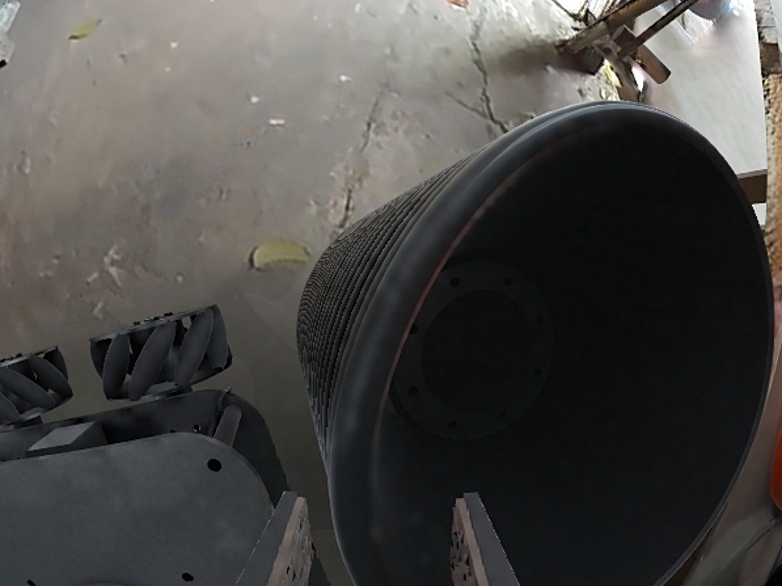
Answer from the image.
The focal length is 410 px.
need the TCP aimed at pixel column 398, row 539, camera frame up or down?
Down
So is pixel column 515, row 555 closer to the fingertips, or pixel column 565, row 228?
Pixel column 515, row 555
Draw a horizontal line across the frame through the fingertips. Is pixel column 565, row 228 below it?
No
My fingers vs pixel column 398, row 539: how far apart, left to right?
Right 0.3 in
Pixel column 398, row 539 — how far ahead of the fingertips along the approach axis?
2.4 in
